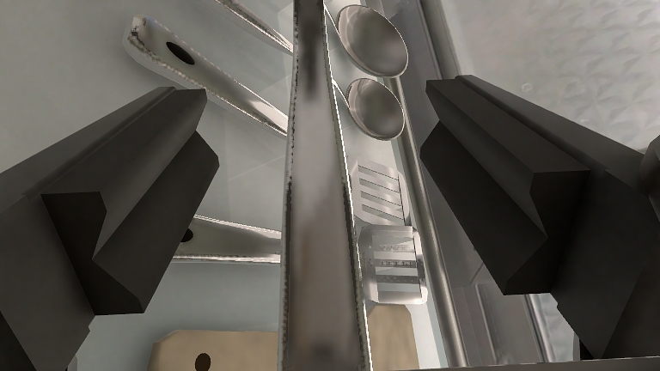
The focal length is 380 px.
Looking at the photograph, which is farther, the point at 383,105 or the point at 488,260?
the point at 383,105

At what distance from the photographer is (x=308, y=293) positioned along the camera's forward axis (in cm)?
9.4

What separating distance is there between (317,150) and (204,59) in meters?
0.143

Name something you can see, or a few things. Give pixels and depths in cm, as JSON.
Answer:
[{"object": "plain steel ladle", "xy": [369, 109], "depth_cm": 44.2}, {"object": "steel wok spatula", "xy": [311, 304], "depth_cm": 9.3}]

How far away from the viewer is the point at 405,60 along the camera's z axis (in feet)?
1.584

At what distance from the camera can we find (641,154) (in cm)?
5.1

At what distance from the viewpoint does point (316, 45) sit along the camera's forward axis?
0.130 m

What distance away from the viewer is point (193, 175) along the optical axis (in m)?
0.088

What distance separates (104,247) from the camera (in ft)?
0.184

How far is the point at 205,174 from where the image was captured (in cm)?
9.3

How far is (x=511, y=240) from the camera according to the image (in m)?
0.061

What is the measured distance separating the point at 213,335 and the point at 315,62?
0.138 meters

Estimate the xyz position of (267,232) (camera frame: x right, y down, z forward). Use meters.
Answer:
(-0.035, 0.027, 0.216)

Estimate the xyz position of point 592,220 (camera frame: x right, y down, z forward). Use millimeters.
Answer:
(34, 5, 50)

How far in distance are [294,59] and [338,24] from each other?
0.358 m

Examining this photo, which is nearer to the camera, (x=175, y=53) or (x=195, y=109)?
(x=195, y=109)

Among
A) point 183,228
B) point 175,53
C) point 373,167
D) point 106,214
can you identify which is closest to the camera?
point 106,214
